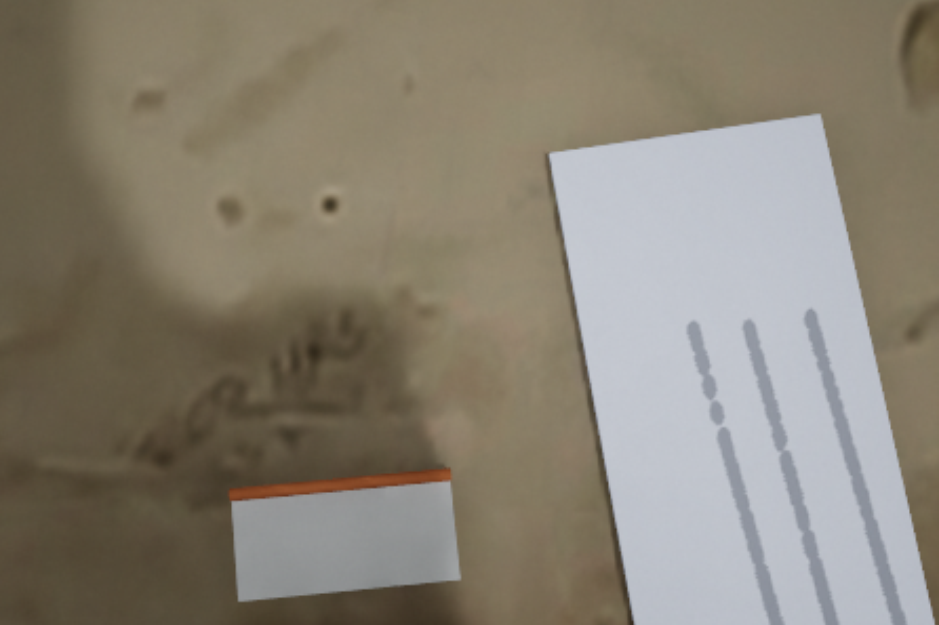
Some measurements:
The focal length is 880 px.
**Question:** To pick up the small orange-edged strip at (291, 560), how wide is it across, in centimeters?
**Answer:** 2.0

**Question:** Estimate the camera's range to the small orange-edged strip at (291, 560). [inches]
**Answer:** 6.2

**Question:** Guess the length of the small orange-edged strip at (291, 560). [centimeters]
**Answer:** 4.0

